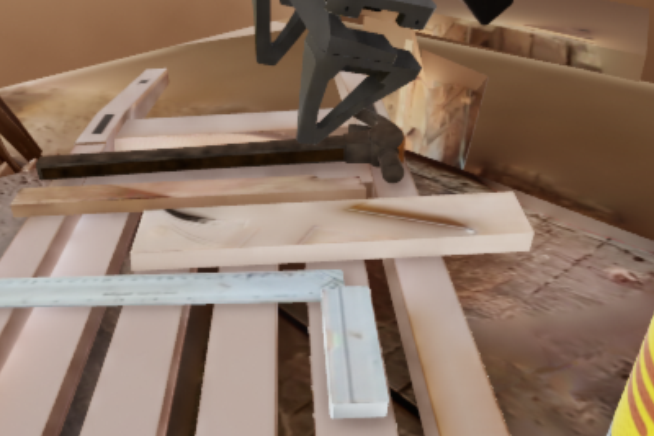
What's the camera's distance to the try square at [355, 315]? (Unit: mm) 419 millimeters
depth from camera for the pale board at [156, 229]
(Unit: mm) 526 millimeters
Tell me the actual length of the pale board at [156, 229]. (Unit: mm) 300 millimeters
